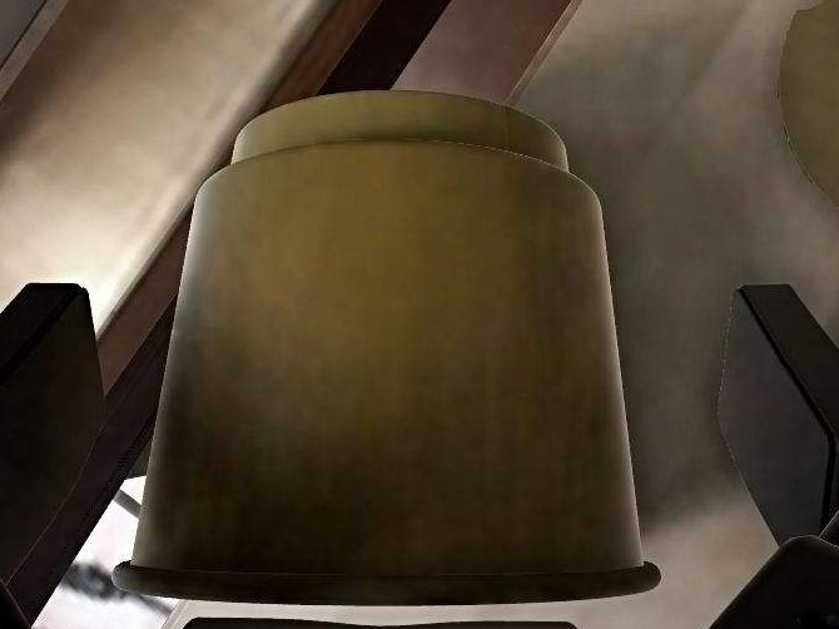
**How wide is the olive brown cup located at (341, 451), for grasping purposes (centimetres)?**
Around 5.6 cm, I'd say.

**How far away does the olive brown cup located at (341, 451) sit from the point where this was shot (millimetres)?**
I'd say 103 mm.

